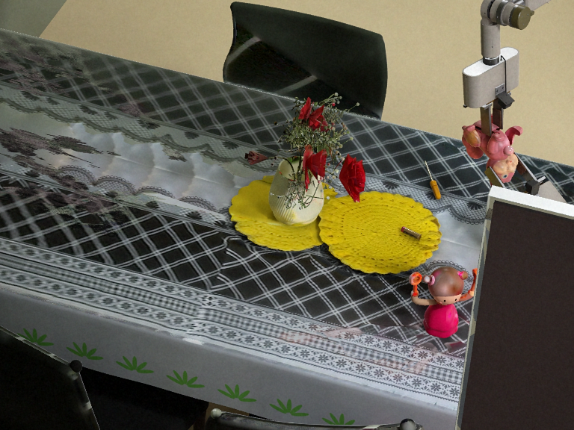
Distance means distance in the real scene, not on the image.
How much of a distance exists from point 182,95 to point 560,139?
5.211 feet

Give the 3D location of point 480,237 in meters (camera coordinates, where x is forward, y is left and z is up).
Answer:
(4.495, -0.448, -0.053)

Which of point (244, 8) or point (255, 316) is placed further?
point (244, 8)

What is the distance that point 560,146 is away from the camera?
19.577ft

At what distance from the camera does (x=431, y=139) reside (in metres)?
4.760

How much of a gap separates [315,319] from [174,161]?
0.623 meters

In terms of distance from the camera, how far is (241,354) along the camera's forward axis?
4187mm

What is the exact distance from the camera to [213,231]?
447.6cm

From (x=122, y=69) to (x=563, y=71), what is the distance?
73.57 inches

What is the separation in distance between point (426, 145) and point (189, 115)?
587mm

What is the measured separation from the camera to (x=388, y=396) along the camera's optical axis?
4116mm

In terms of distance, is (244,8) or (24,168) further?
(244,8)

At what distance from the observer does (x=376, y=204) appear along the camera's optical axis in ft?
14.925

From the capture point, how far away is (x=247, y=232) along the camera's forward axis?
4463 mm

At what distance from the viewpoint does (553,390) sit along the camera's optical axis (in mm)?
3021

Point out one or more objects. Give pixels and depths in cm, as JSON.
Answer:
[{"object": "pink animal toy", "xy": [484, 143], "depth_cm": 434.1}, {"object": "pink dress doll toy", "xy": [436, 317], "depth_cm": 421.9}, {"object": "rose bouquet", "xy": [351, 172], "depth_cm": 436.5}, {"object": "yellow crochet mat", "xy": [383, 218], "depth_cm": 451.6}]

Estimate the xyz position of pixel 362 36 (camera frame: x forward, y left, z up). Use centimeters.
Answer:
(486.2, -18.7, 44.5)
